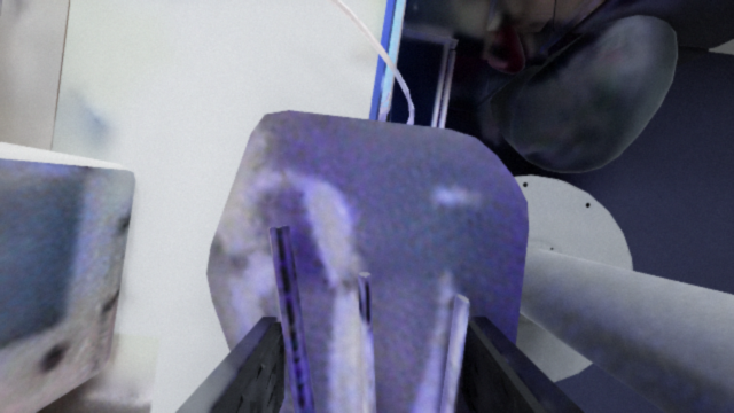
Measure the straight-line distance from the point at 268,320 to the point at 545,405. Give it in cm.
6.1 centimetres
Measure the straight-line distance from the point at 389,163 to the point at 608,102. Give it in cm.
72.9 centimetres
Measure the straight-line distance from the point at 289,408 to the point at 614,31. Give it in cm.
78.1 centimetres
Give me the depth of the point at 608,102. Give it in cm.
That's 54.5 centimetres.
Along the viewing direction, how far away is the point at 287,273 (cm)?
That's 6.5 centimetres.
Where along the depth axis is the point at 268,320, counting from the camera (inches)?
About 2.7 inches from the camera.
